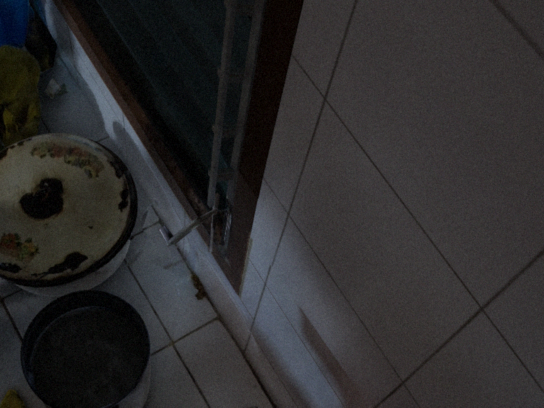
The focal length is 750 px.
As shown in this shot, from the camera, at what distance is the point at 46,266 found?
43.82 inches

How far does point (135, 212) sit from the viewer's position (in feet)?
3.894

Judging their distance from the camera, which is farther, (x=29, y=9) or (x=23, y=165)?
(x=29, y=9)

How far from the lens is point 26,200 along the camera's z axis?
1.145 metres

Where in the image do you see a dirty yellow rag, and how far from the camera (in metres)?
[18, 106], 1.290 metres

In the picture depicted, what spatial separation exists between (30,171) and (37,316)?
251 mm

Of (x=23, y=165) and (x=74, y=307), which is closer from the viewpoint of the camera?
(x=74, y=307)

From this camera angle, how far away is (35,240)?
3.683ft

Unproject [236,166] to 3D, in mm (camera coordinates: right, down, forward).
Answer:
(-39, -42, 841)

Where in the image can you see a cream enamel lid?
(44, 222)

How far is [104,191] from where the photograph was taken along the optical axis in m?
1.166

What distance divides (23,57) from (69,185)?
35.6 centimetres

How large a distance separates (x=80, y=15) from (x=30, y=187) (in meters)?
0.299

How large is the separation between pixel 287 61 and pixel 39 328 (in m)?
0.625

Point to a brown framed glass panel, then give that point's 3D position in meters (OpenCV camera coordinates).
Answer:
(215,151), at (-0.060, -0.055, 0.800)

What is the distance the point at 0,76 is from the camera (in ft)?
4.433

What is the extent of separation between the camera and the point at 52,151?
3.914ft

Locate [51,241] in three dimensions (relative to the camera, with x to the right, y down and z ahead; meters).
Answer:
(-0.328, 0.056, 1.123)

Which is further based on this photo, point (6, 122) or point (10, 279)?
point (6, 122)

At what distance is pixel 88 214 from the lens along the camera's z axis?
3.757 feet
